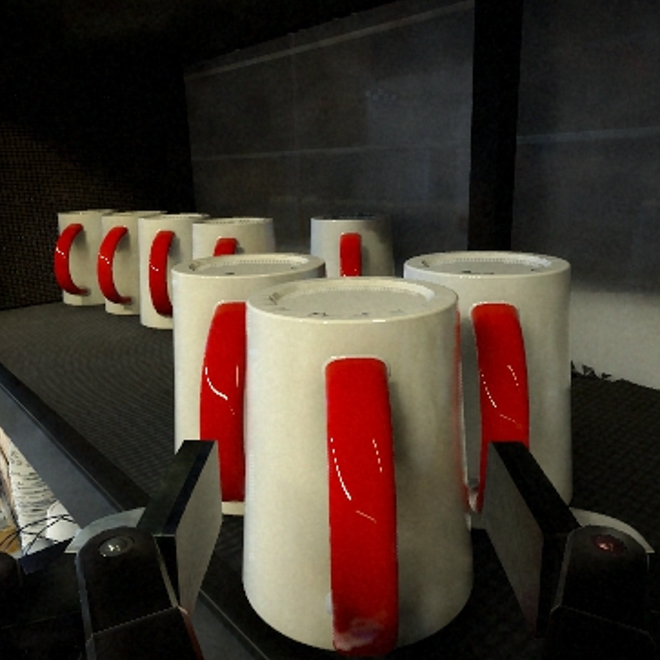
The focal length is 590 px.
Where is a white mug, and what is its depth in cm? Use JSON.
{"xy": [320, 360], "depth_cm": 17.4}
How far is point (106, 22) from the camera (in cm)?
58.0
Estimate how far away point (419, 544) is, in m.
0.189
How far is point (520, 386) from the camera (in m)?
0.208
